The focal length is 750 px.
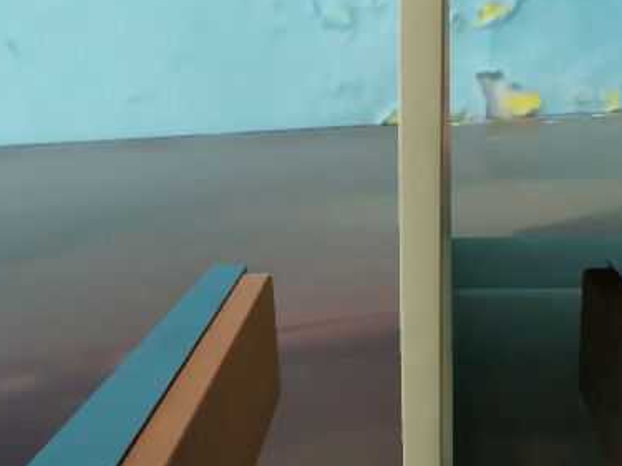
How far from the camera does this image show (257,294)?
7.9 centimetres

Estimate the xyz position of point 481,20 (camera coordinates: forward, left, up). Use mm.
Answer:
(477, -111, 138)

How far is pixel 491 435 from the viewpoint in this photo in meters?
0.134

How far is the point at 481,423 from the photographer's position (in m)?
0.138

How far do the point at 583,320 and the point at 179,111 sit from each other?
0.412m

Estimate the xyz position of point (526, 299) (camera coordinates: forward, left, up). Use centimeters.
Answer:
(19.2, -5.6, -1.8)

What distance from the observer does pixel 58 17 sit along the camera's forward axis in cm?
44.7

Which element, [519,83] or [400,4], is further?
[519,83]

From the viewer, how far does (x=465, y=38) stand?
47.9 centimetres

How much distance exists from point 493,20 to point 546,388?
378 millimetres

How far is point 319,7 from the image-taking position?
0.462m

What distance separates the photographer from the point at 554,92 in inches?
19.56

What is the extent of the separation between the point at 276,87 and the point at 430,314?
43.8 centimetres

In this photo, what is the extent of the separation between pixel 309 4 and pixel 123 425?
0.433 m

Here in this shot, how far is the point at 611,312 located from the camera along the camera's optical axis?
6.8cm

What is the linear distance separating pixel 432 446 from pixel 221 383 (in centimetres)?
2.1

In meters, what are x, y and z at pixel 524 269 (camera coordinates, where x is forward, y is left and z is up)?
(0.211, -0.062, -0.011)

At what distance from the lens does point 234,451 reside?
68 mm
